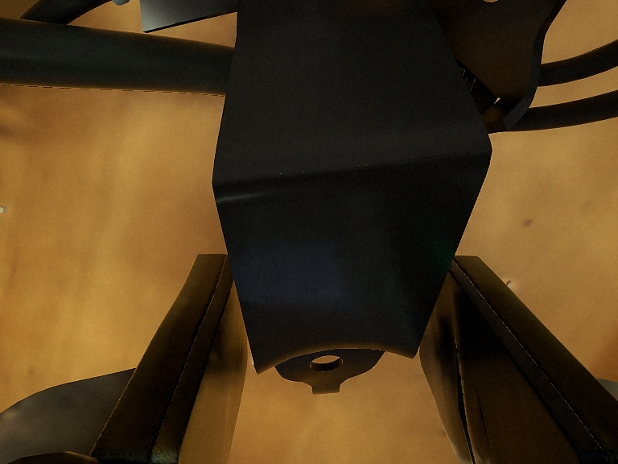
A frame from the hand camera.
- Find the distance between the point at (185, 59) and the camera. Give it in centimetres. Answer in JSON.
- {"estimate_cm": 6.2}
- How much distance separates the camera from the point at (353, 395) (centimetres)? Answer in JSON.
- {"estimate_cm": 14.1}
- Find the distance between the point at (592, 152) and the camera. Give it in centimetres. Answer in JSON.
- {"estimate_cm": 11.9}
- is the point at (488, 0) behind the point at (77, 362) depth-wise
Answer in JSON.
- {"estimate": false}
